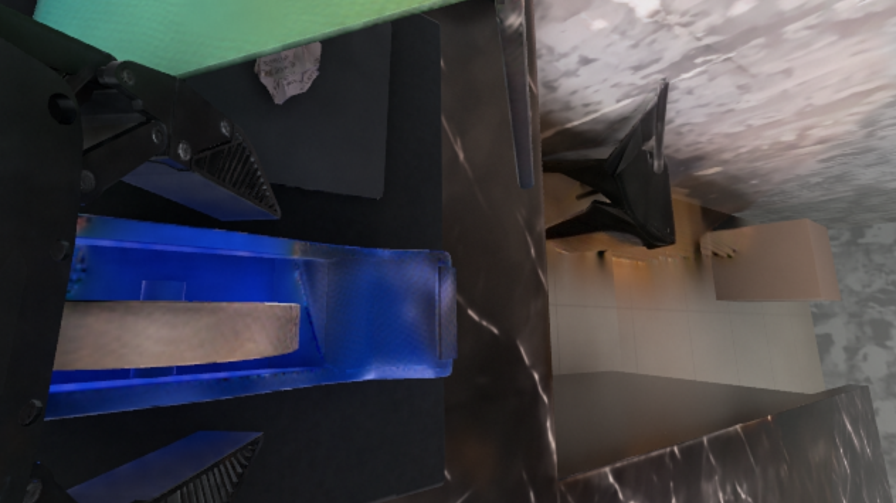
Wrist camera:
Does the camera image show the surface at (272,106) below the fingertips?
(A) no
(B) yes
A
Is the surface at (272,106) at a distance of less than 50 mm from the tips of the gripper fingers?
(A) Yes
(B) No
B
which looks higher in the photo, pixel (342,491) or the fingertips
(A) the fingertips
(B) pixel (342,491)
A
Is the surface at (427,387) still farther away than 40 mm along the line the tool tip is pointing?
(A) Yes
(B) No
A
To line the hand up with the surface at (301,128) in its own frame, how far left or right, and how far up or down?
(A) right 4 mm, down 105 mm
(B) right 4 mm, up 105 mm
B
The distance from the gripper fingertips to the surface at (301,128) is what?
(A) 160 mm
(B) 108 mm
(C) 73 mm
B
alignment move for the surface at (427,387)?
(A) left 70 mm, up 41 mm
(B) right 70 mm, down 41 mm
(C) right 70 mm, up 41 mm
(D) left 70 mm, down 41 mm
B
